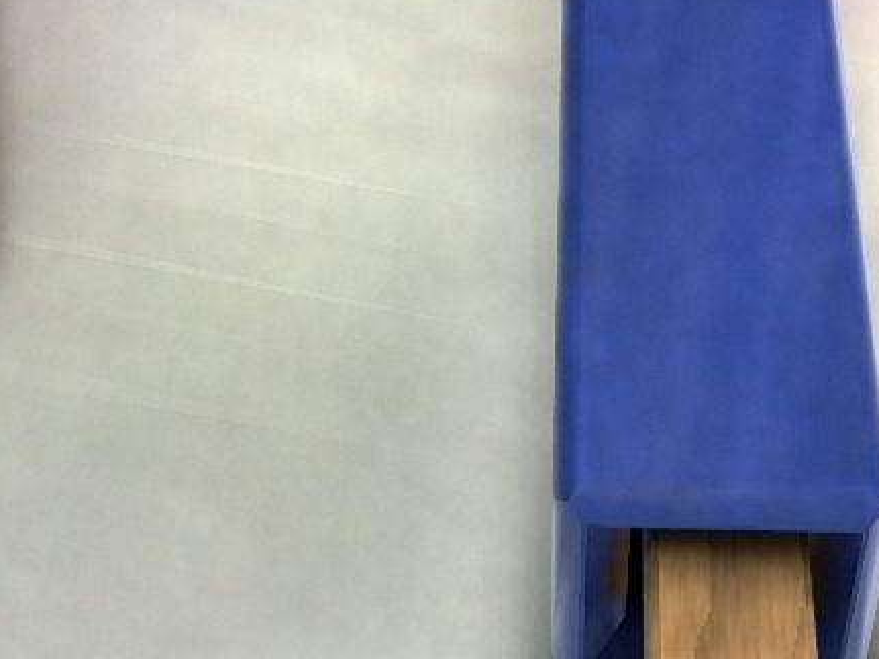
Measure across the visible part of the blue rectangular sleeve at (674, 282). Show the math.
Physical size: about 3.4 cm
Edges: (557, 282), (870, 282)
Size in the image = 870 - 557 = 313 px
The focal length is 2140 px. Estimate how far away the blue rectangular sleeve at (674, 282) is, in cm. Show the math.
Distance from the camera = focal length * physical size / size in the image = 2140 * 3.4 / 313 = 23.2 cm
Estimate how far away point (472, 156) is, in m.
0.290
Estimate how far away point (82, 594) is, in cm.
24.2
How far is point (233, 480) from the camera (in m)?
0.253
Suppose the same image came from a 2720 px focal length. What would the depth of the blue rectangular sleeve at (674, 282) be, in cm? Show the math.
Distance from the camera = focal length * physical size / size in the image = 2720 * 3.4 / 313 = 29.5 cm
